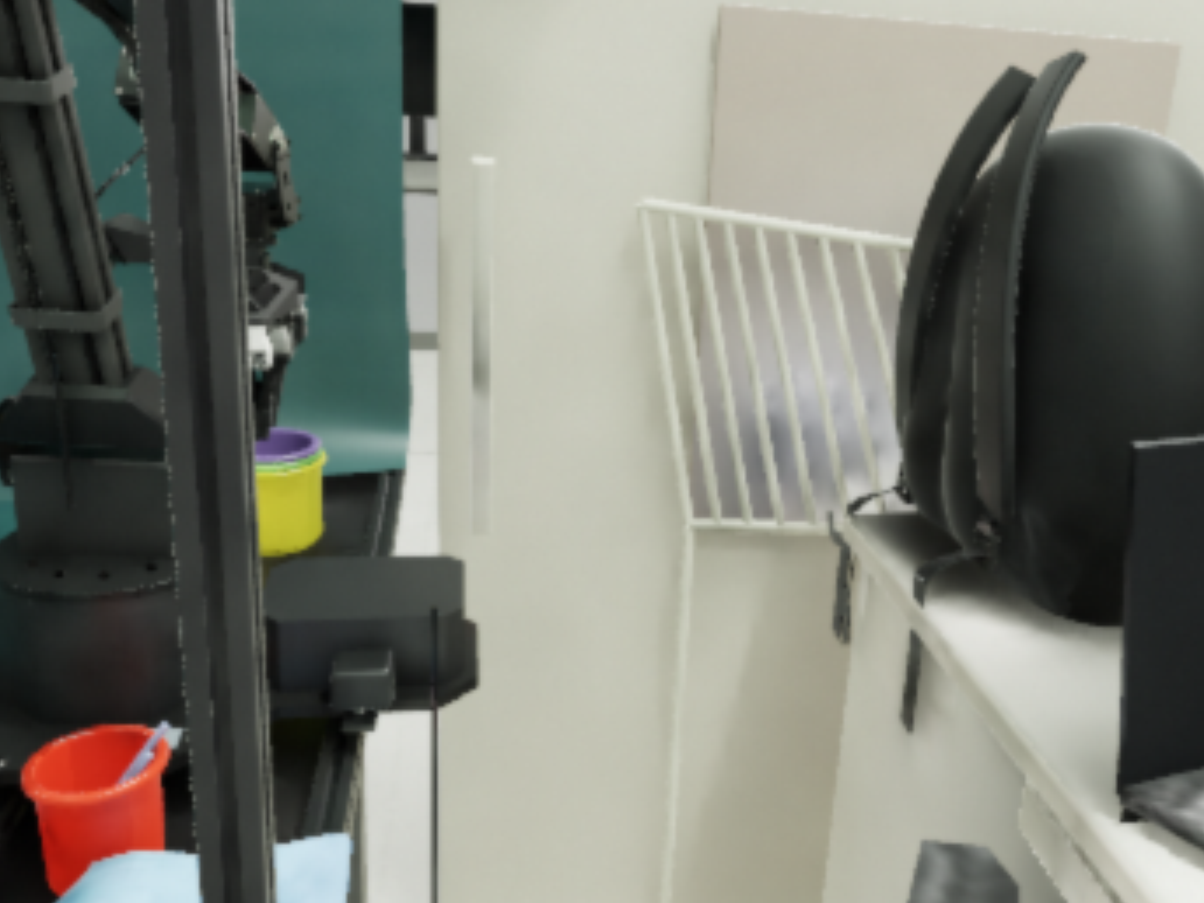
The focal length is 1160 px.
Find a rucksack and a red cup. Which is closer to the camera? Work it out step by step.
Rucksack: at (1111, 243), depth ≈ 87.5 cm
Red cup: at (71, 813), depth ≈ 53.0 cm
Compare the depths: 53.0 < 87.5
Closer to the camera: red cup
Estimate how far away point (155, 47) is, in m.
0.29
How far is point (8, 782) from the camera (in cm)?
57.4
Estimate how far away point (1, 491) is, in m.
0.98
